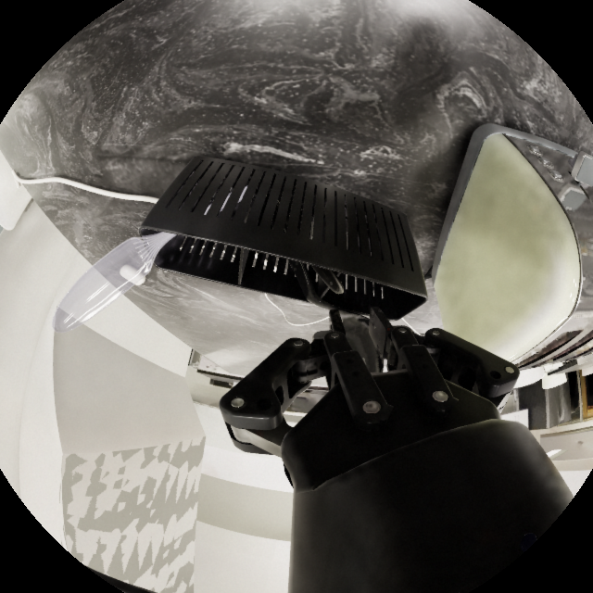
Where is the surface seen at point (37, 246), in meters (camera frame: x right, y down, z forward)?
(-0.782, -0.150, 0.389)

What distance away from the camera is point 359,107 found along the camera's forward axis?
0.485 ft

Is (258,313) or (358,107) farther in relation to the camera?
(258,313)

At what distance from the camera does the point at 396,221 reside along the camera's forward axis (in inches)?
8.90

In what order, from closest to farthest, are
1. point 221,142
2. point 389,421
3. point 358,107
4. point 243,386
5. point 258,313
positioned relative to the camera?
point 389,421, point 243,386, point 358,107, point 221,142, point 258,313

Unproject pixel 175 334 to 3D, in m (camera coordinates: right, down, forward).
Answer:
(-0.472, 0.146, 0.832)

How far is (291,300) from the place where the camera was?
46.6 cm

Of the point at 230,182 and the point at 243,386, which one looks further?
the point at 230,182

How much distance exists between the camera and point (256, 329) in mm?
642

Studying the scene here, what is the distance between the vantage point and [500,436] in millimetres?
28

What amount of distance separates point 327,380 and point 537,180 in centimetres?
18.9

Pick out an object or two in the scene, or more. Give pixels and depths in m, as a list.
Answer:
- translucent utensil (89, 286): 0.139 m
- black cutlery holder (328, 236): 0.186 m

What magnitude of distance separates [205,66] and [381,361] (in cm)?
30.3

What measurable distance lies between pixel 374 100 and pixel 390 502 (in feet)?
0.754

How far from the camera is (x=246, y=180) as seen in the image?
197 millimetres

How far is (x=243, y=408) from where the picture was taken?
3.02 inches

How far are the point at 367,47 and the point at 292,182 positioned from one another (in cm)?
14.6

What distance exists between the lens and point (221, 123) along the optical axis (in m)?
0.171
